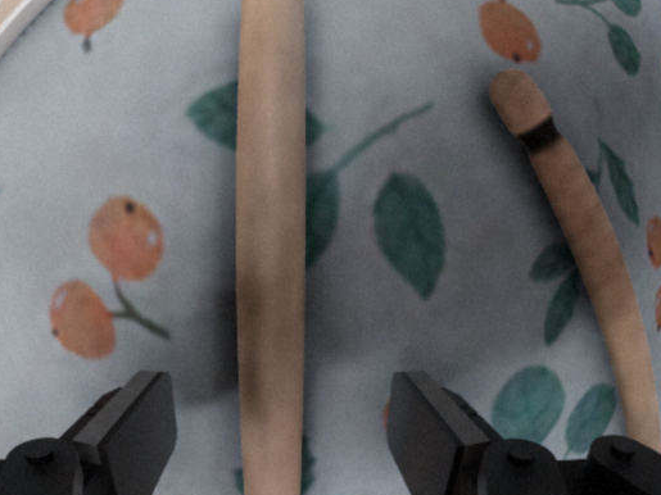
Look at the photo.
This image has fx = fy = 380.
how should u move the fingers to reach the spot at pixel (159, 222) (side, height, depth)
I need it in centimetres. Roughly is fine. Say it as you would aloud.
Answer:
left: three centimetres, up: five centimetres, forward: two centimetres
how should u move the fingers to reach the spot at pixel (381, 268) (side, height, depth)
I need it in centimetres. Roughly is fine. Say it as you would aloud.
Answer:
right: three centimetres, up: three centimetres, forward: two centimetres
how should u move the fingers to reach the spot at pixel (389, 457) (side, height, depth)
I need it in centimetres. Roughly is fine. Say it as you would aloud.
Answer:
right: three centimetres, down: three centimetres, forward: two centimetres
